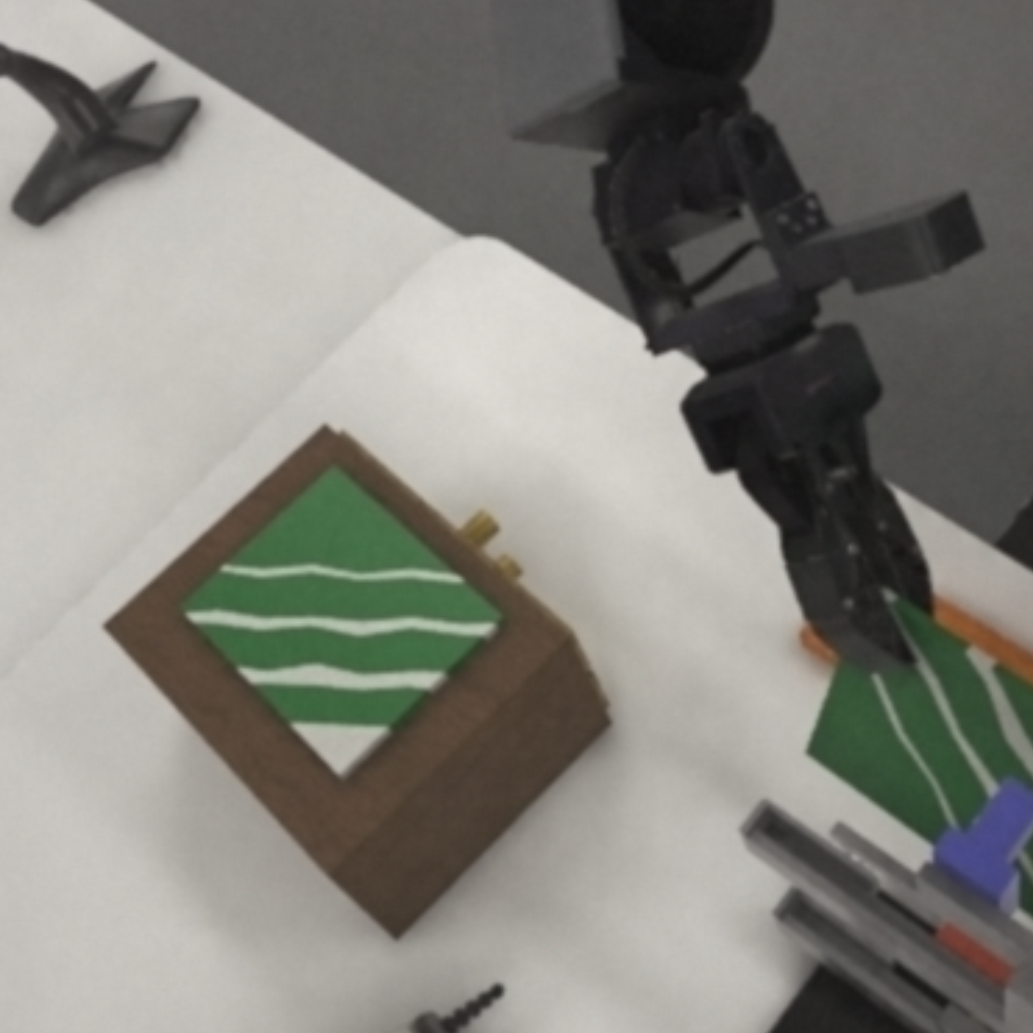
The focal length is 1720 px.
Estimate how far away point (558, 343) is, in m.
1.174
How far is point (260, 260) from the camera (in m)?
1.338
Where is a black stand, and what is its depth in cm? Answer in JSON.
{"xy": [71, 154], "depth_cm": 141.5}
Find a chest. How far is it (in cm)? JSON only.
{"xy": [410, 845], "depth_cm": 92.3}
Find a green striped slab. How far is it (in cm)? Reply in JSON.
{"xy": [382, 633], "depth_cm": 93.7}
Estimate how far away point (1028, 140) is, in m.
2.113
